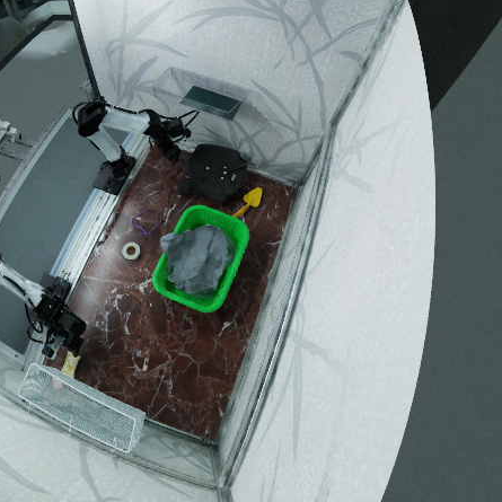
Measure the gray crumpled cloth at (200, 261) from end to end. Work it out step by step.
Physical size: about 26.5 cm
Endpoints: (194, 230), (209, 298)
Size in pixels = sqrt((209 - 194)^2 + (298 - 230)^2) = 70 px
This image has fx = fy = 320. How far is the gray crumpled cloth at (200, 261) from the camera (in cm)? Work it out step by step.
Distance = focal length * physical size / size in pixels = 320 * 26.5 / 70 = 121.1 cm
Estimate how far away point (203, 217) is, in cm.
126.2
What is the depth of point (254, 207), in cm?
135.7
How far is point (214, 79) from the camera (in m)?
1.076
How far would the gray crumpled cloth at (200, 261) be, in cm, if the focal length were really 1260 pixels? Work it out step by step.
Distance = focal length * physical size / size in pixels = 1260 * 26.5 / 70 = 477.0 cm
